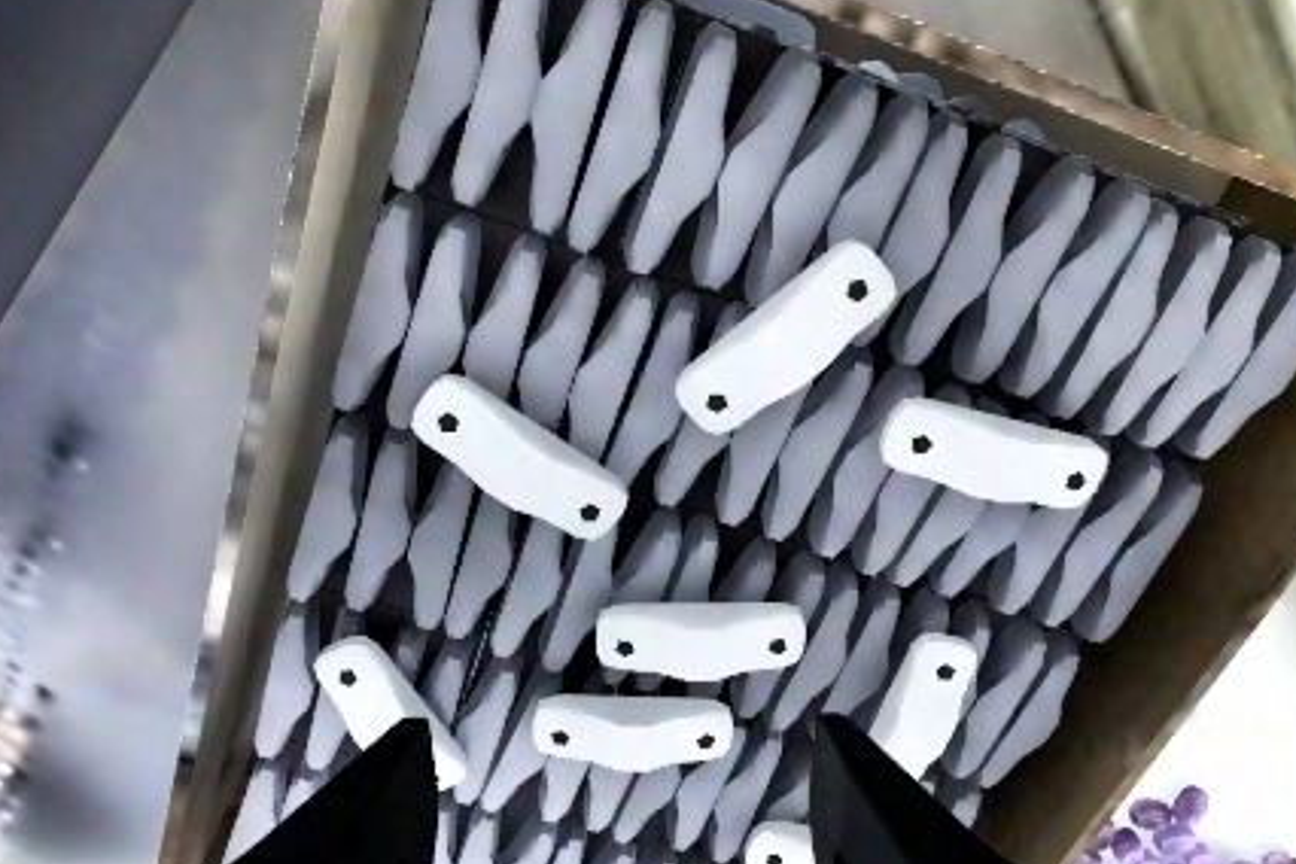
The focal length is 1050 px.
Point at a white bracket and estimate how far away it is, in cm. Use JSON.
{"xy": [649, 649], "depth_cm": 14.3}
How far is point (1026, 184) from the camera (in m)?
0.13
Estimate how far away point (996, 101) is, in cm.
15.9
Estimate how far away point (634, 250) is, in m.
0.12
